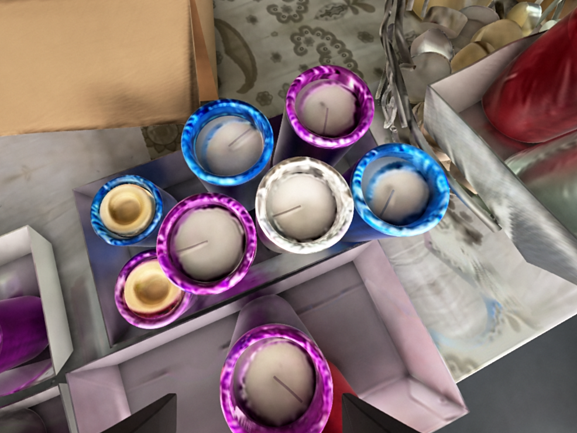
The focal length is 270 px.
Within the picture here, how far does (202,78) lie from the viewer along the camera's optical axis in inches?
8.44

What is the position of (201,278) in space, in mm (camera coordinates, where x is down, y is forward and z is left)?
(30, 133, 45)

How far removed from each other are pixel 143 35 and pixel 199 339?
8.90 inches

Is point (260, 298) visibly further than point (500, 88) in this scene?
Yes

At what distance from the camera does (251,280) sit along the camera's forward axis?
0.701 ft

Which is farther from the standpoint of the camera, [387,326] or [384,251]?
[387,326]

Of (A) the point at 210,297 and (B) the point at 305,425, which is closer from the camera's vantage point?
(B) the point at 305,425

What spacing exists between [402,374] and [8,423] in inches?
11.69

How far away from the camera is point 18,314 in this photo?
17.9cm

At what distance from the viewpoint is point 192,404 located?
0.718 feet

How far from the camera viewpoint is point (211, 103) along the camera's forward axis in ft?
0.464

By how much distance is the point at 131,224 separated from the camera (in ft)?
0.578

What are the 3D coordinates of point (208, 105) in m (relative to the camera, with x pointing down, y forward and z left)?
(-0.064, 0.141, 0.047)

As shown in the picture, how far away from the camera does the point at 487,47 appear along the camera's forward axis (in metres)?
0.215

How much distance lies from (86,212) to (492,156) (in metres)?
0.265

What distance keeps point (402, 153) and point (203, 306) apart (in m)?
0.168

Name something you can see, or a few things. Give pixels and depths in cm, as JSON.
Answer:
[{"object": "grey tray", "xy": [546, 239], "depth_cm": 13.6}, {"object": "blue cylinder", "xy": [407, 196], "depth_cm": 15.8}, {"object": "purple cylinder", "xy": [268, 376], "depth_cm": 13.8}]

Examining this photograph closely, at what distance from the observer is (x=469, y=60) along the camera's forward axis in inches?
8.52
